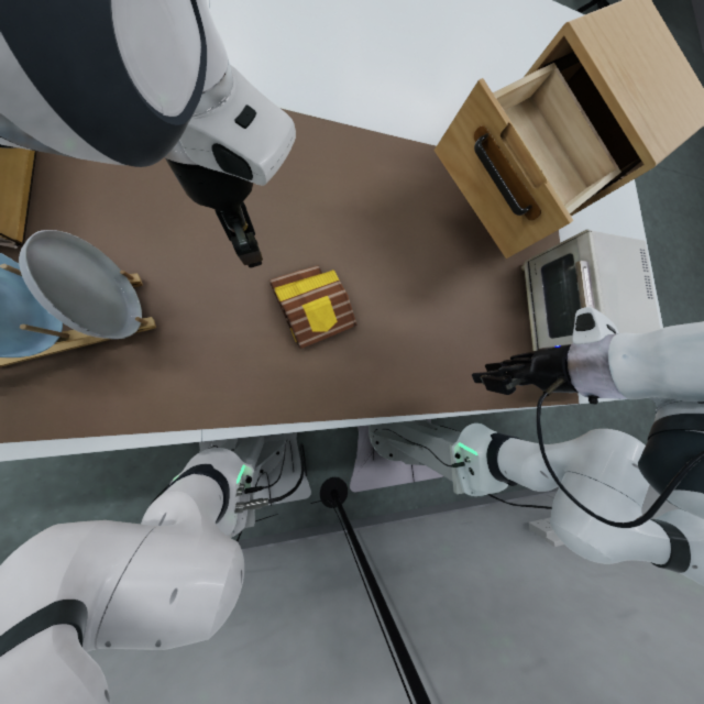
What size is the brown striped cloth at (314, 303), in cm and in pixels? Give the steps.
Real size ~ 17.8 cm
Edges: (300, 270), (328, 336)
Apparent size = sqrt((328 - 300)**2 + (336 - 270)**2) = 72 px
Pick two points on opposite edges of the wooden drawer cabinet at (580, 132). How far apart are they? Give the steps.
Real size ~ 33.9 cm
Edges: (534, 62), (618, 189)
Apparent size = sqrt((618 - 534)**2 + (189 - 62)**2) = 152 px
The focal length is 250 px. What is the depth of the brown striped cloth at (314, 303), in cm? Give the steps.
Depth = focal length * real size / apparent size = 250 * 17.8 / 72 = 61.8 cm
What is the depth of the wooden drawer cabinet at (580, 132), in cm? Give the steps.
Depth = focal length * real size / apparent size = 250 * 33.9 / 152 = 55.8 cm
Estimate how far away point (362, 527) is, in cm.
124.4
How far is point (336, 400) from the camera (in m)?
0.61
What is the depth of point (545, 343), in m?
0.74
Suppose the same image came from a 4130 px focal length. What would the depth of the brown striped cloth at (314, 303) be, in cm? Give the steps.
Depth = focal length * real size / apparent size = 4130 * 17.8 / 72 = 1021.0 cm
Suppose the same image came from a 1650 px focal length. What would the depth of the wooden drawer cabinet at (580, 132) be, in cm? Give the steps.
Depth = focal length * real size / apparent size = 1650 * 33.9 / 152 = 368.0 cm
